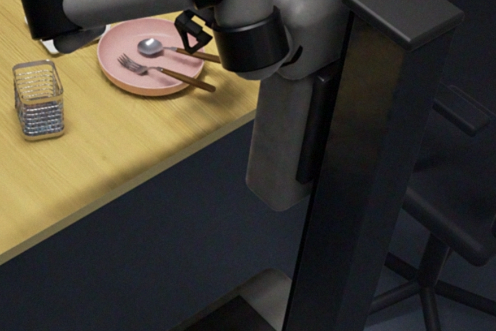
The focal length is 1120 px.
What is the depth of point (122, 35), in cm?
213.4
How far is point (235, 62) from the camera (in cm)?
150.0
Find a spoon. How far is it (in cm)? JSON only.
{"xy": [156, 45], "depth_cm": 212.5}
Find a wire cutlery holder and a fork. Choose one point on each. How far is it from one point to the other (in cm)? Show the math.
Wire cutlery holder: pixel (22, 114), depth ≈ 190.4 cm
Fork: pixel (177, 76), depth ≈ 202.6 cm
Offset across the image ≈ 26.9 cm
Depth offset = 202.6 − 190.4 = 12.2 cm
Distance = √(offset across the image² + depth offset²) = √(26.9² + 12.2²) = 29.5 cm
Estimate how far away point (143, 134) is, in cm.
197.4
